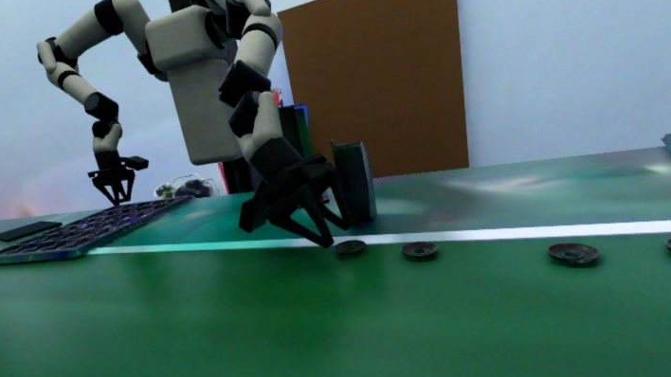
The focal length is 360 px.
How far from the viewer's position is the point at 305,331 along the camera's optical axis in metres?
0.302

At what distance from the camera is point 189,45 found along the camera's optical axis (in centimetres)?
92.9

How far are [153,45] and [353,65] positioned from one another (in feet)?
4.625

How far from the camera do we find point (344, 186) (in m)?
0.500

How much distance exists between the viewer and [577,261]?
34.4 cm

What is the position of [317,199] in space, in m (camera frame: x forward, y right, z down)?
(0.501, -0.028, 0.016)

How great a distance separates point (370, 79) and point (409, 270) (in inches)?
76.55

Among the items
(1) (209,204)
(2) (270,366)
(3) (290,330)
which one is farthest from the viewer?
(1) (209,204)

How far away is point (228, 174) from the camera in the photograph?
1.166 metres

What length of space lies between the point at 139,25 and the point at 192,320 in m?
0.954

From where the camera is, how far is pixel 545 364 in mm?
235

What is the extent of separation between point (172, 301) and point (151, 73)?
90.9 centimetres

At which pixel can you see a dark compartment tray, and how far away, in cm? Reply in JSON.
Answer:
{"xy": [46, 254], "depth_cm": 63.5}

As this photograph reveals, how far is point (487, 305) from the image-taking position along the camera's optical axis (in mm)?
305

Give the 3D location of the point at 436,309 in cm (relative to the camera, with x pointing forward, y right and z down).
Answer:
(30.9, 8.3, 10.3)

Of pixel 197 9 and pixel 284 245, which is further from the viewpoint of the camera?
pixel 197 9

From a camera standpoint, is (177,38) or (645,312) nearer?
(645,312)

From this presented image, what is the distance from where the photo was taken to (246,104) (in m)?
0.456
